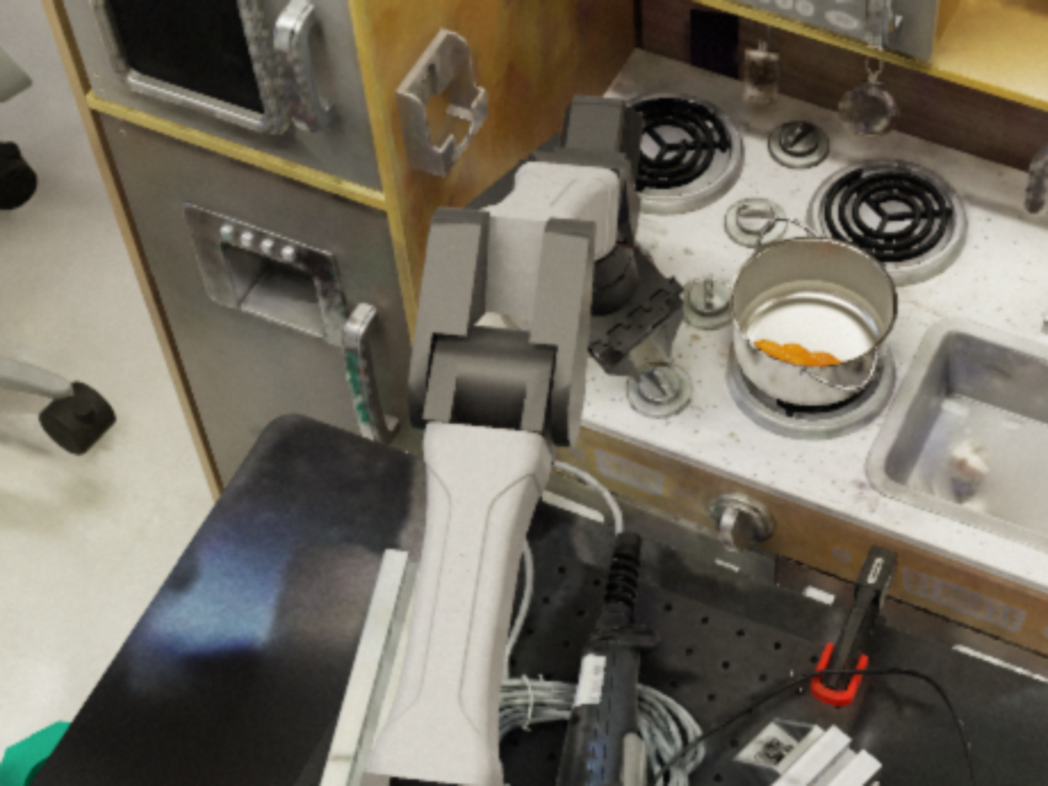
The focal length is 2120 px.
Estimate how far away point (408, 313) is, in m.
1.633
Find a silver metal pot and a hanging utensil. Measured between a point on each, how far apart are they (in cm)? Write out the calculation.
Silver metal pot: pixel (839, 304), depth ≈ 168.2 cm
Hanging utensil: pixel (862, 105), depth ≈ 173.2 cm
Difference in the image plane ≈ 16.7 cm
Depth difference = 173.2 - 168.2 = 5.0 cm
Straight-line distance = sqrt(difference in the image plane^2 + depth difference^2) = sqrt(16.7^2 + 5.0^2) = 17.4 cm
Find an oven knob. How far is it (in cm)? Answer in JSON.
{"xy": [737, 529], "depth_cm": 163.9}
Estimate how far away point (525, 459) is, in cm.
114.6
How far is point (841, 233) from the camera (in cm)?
174.6
